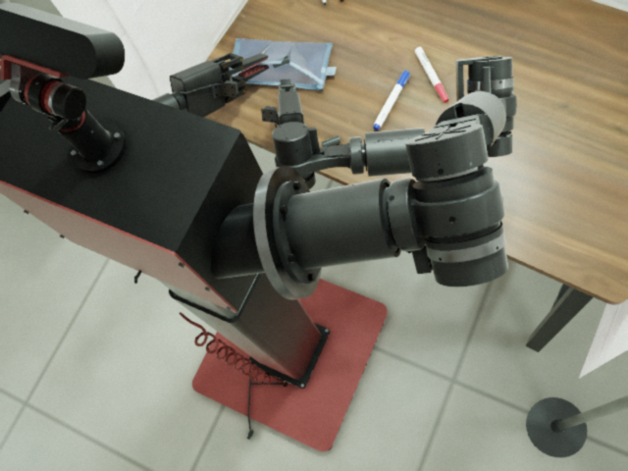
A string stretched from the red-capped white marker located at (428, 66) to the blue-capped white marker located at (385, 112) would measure 0.5 feet.
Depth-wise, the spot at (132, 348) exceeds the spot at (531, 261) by 2.8 feet.
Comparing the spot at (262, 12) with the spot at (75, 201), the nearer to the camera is the spot at (75, 201).
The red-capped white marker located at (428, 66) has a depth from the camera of 4.3 feet.
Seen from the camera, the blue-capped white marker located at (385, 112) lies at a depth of 4.2 feet.
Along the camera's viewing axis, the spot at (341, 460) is 5.8 feet out.
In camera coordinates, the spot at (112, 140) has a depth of 2.4 feet.
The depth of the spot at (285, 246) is 2.4 feet.
